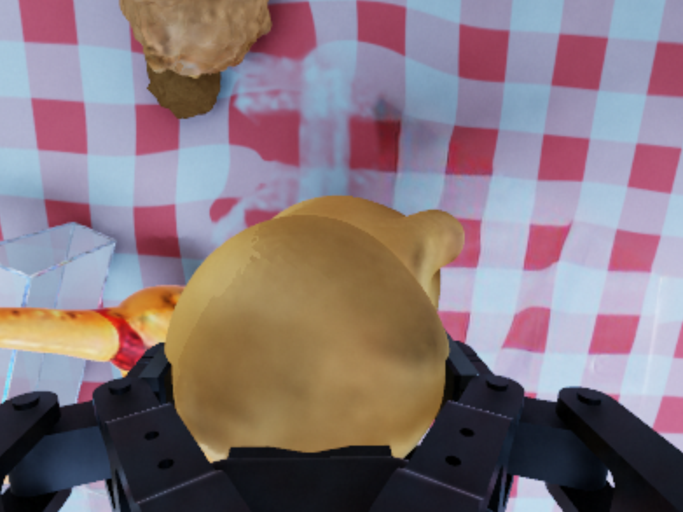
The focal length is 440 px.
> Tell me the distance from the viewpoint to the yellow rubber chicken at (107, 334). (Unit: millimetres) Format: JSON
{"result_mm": 267}
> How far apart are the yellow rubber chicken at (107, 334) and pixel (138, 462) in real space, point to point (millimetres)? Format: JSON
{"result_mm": 231}
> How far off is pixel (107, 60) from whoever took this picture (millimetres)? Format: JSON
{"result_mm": 345}
